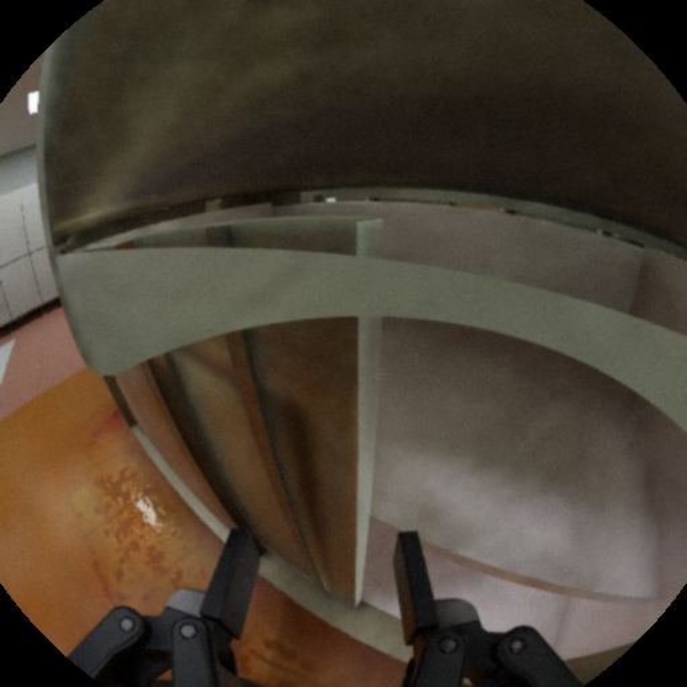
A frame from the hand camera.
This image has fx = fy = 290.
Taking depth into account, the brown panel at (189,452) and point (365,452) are 23.9 centimetres apart.
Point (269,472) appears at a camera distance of 19.0 centimetres.
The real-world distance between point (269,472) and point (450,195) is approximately 115.8 centimetres.
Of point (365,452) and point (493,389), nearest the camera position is point (365,452).
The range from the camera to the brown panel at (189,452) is 27.1 centimetres.
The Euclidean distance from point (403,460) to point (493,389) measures 23.3 centimetres.
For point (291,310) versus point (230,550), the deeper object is point (230,550).
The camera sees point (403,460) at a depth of 35.1 centimetres.
